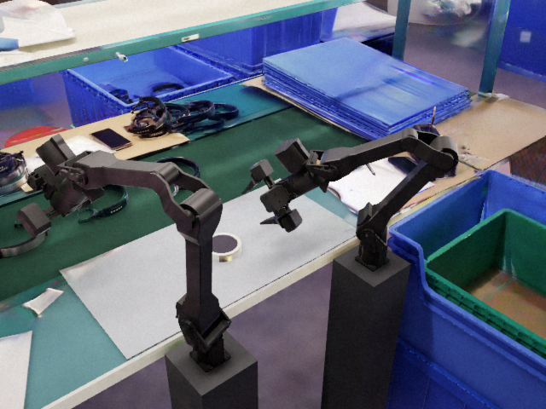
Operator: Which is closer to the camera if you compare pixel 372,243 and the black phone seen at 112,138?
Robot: Pixel 372,243
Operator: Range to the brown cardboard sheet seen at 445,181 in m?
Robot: Around 1.78 metres
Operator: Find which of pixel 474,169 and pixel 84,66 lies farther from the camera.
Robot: Pixel 84,66
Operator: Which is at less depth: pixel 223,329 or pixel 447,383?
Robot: Pixel 223,329
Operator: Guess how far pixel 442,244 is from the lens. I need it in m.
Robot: Around 1.84 metres
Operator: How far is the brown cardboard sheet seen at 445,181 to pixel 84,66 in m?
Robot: Around 1.88 metres
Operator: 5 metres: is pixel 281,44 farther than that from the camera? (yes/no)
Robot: No
